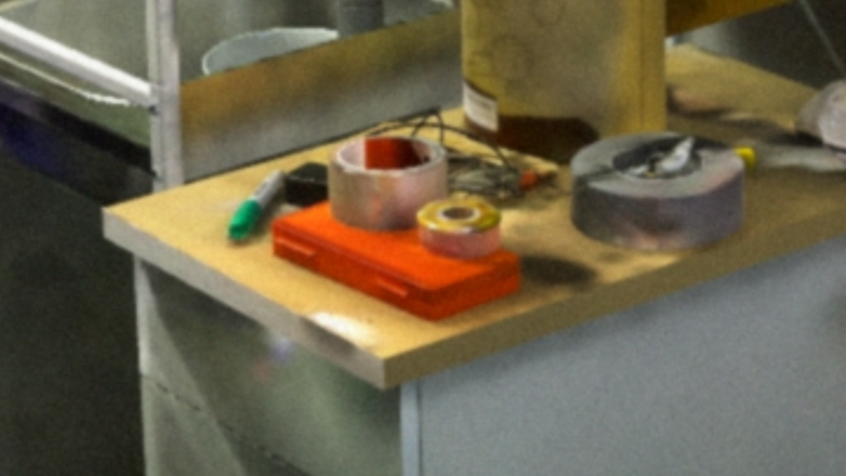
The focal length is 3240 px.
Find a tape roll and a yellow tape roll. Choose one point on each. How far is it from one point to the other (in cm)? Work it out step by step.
Tape roll: at (401, 168), depth ≈ 263.7 cm
Yellow tape roll: at (458, 229), depth ≈ 250.2 cm
Gap across the image ≈ 6.0 cm
Depth gap = 263.7 - 250.2 = 13.5 cm
Straight-line distance = √(gap across the image² + depth gap²) = √(6.0² + 13.5²) = 14.8 cm
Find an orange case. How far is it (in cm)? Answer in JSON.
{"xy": [347, 258], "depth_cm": 252.7}
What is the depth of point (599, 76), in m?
2.755
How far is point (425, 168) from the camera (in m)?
2.563
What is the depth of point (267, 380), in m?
2.599
